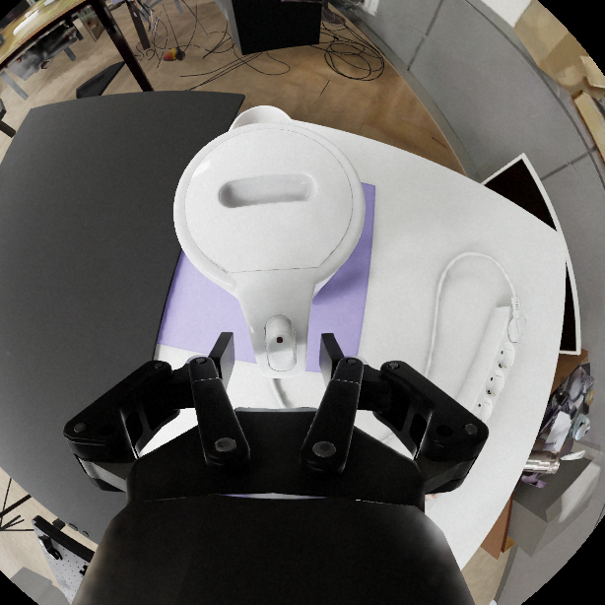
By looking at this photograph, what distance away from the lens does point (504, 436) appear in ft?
1.141

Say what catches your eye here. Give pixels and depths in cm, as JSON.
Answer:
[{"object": "kettle power cord", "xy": [452, 261], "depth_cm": 33.1}, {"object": "white kettle", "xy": [284, 246], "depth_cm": 14.9}, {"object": "white power strip", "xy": [492, 361], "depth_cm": 30.7}]

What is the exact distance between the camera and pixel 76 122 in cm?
30.2

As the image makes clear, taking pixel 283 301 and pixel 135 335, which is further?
pixel 135 335

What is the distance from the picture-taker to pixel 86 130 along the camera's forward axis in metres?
0.304

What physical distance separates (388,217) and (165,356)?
1.153ft

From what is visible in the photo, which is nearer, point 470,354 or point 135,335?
point 135,335

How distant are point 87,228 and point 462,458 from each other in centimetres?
46.5

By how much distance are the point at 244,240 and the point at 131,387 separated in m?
0.098

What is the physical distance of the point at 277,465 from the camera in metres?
0.063

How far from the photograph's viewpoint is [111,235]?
0.303 meters

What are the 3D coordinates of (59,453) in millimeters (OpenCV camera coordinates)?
(-413, 271, 278)

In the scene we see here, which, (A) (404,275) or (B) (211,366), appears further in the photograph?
(A) (404,275)

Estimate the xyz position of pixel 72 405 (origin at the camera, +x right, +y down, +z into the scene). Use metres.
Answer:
(-0.350, 0.164, 0.287)

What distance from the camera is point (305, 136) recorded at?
0.512 feet

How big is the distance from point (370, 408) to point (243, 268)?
99 millimetres

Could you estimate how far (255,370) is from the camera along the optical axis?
1.058ft

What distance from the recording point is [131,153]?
0.310 meters
